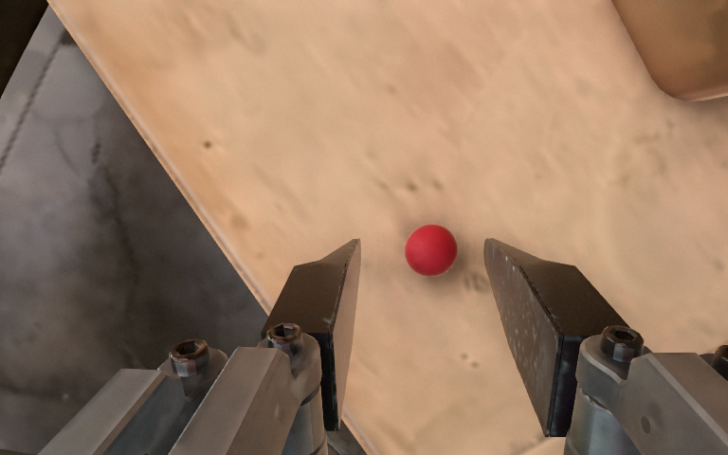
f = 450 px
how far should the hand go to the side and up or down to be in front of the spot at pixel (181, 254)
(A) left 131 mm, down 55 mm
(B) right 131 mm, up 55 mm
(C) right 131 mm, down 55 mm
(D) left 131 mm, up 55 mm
(A)

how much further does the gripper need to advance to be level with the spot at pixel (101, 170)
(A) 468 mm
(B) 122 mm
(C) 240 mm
(B)

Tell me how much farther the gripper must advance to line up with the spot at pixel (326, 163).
13 mm

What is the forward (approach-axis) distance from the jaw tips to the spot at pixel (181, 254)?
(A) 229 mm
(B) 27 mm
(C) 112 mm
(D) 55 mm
(C)

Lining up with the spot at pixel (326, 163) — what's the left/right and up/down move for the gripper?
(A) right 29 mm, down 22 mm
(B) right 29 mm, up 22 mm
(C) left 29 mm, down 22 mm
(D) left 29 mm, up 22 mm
(D)

